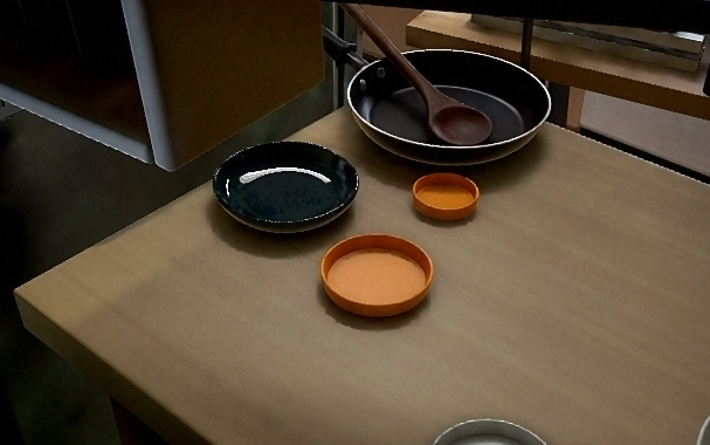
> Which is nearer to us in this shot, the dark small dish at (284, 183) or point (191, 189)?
dark small dish at (284, 183)
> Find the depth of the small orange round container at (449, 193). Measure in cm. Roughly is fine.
78
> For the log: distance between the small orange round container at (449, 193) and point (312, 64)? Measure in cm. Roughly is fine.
36
